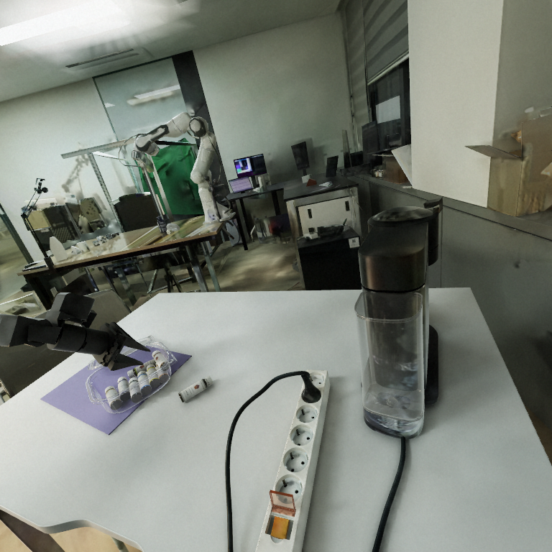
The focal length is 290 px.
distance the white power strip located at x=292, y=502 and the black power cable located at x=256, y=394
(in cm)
15.9 cm or so.
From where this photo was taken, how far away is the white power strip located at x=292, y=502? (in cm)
Approximately 37.2 cm.
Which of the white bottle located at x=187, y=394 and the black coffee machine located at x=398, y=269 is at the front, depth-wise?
The black coffee machine is in front.
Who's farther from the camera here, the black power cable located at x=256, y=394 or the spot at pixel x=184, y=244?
The spot at pixel x=184, y=244 is further.
